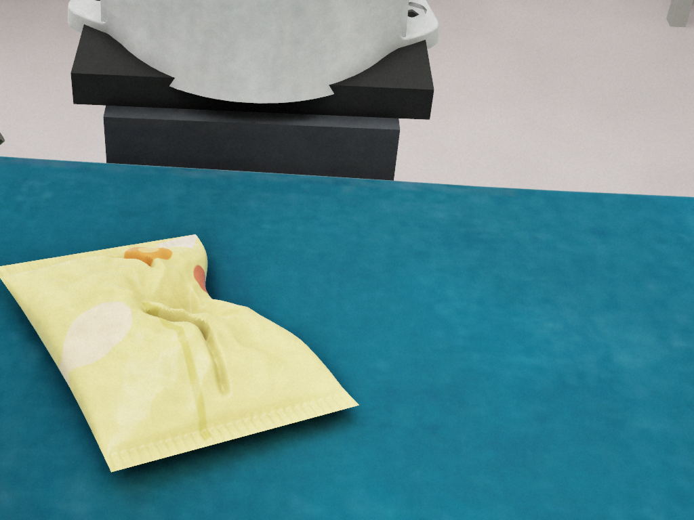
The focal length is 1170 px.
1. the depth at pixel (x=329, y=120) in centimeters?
about 56 centimeters
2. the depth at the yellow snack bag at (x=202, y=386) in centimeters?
about 39 centimeters
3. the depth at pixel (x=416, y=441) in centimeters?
about 41 centimeters
